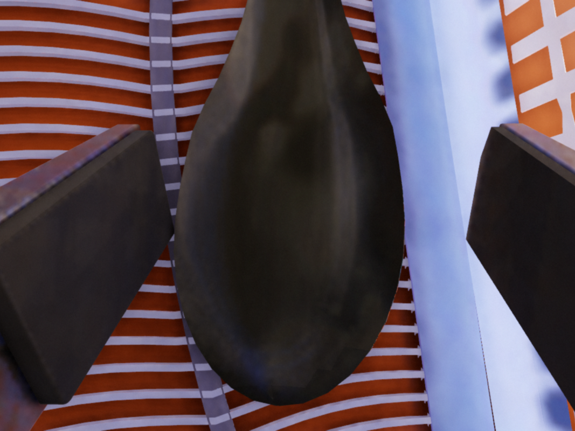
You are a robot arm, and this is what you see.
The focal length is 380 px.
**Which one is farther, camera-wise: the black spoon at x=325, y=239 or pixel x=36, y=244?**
The black spoon at x=325, y=239

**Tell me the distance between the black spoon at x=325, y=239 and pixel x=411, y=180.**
1.3 inches

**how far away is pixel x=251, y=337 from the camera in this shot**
3.2 inches

